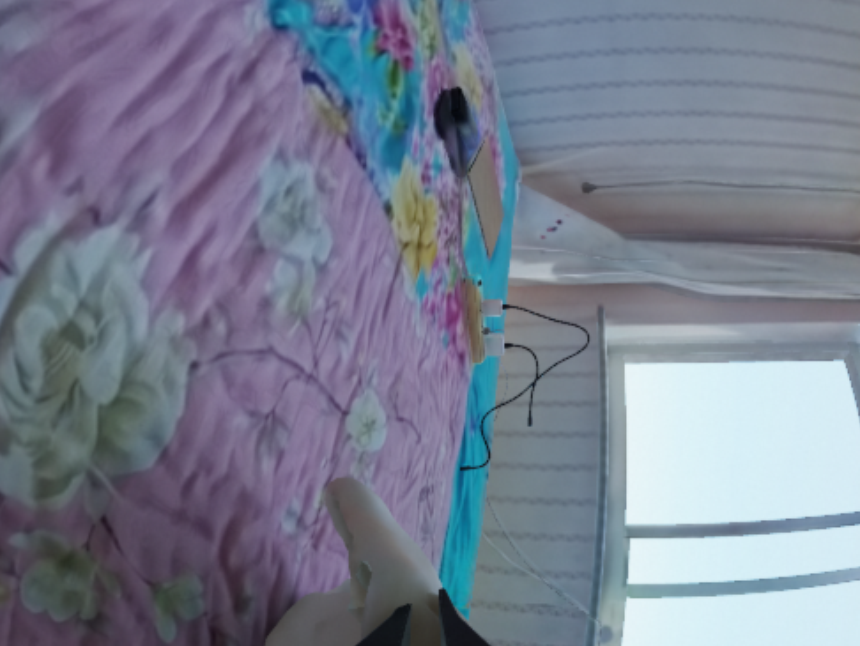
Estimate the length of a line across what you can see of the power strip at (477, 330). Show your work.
Physical size ~ 18.6 cm
Endpoints: (472, 274), (481, 364)
Apparent size = sqrt((481 - 472)**2 + (364 - 274)**2) = 90 px
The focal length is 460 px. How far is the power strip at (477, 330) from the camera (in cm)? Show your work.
Depth = focal length * physical size / apparent size = 460 * 18.6 / 90 = 95.1 cm
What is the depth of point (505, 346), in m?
0.961
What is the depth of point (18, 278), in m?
0.167
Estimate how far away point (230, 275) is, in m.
0.315
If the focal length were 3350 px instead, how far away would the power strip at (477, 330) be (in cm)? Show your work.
Depth = focal length * physical size / apparent size = 3350 * 18.6 / 90 = 692.3 cm
